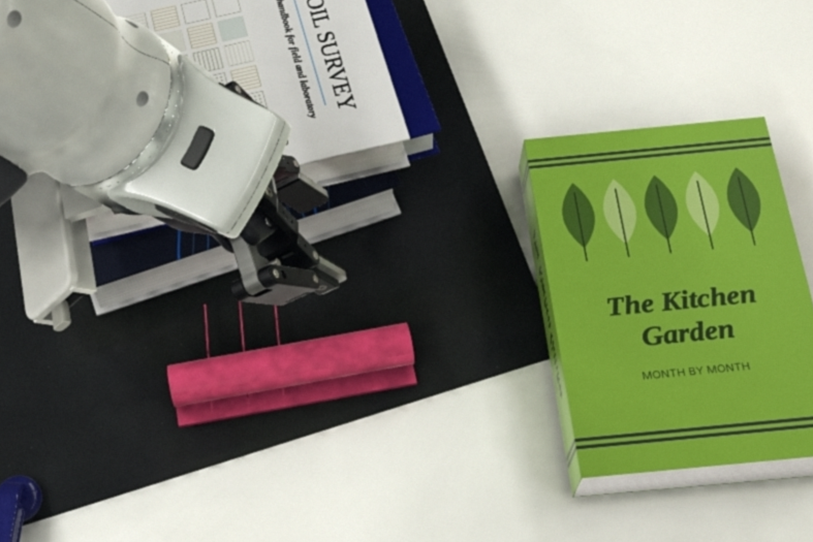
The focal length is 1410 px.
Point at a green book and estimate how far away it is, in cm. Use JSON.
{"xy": [652, 285], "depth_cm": 96.5}
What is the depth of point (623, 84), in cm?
109.2
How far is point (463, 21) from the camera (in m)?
1.125
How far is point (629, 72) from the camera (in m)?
1.096
